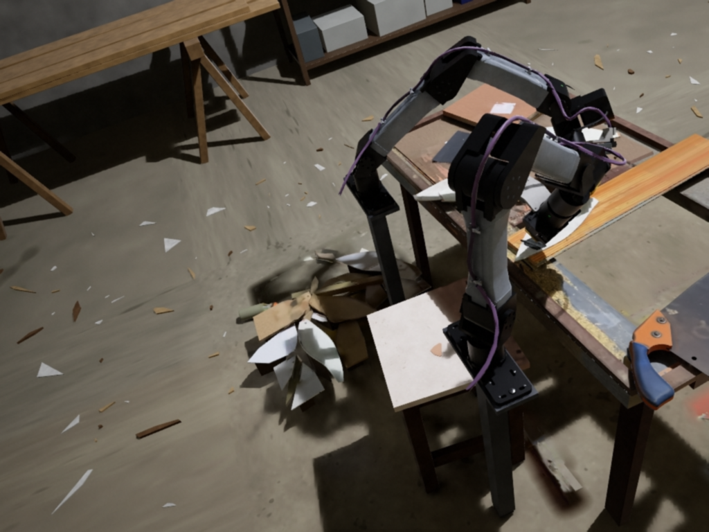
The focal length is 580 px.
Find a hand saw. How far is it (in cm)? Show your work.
Position in the image: (684, 327)
Edge pixels: (656, 309), (699, 370)
Apparent size = sqrt((699 - 656)**2 + (370 - 309)**2) = 75 px
True size ~ 13.6 cm
Distance = focal length * true size / apparent size = 580 * 13.6 / 75 = 105.2 cm
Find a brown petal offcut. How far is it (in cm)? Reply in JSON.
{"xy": [340, 310], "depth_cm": 200.9}
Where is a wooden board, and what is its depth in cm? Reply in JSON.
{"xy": [687, 161], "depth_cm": 132.8}
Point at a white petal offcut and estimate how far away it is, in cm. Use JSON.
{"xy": [277, 343], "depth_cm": 193.0}
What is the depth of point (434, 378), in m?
1.281
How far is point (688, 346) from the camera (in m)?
0.991
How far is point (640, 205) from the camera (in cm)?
126.9
